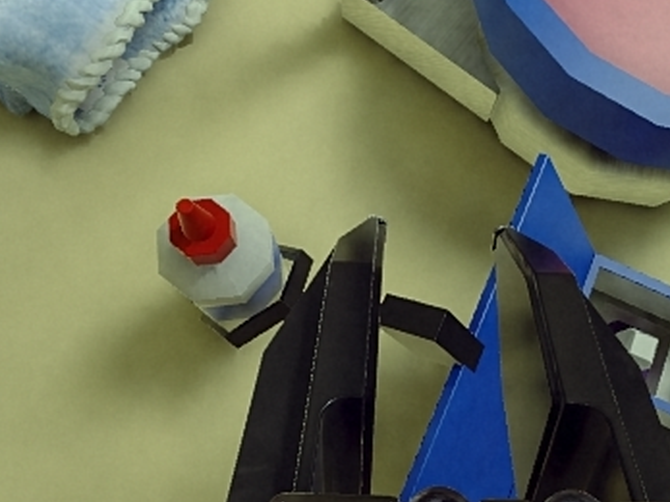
pixel (456, 178) distance from fingertips - 153 mm.
TCP lateral offset to pixel (112, 427) - Left 118 mm.
gripper advance to level with the bottle - 40 mm.
the bottle left-right relation to gripper - Left.
distance from fingertips to pixel (369, 97) - 172 mm.
fingertips to pixel (112, 427) along approach axis - 48 mm.
